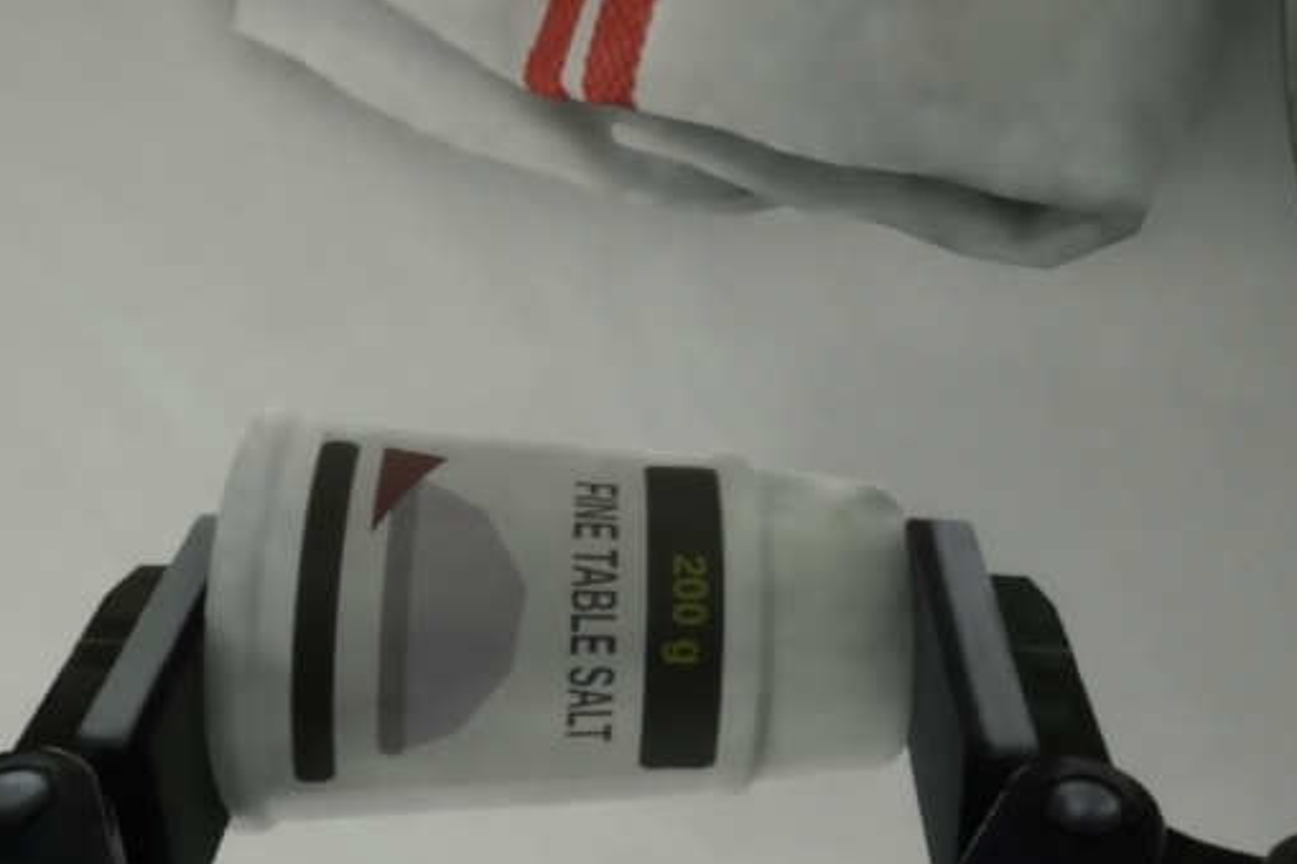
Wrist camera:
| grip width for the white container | 1.4 inches |
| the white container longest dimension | 2.7 inches |
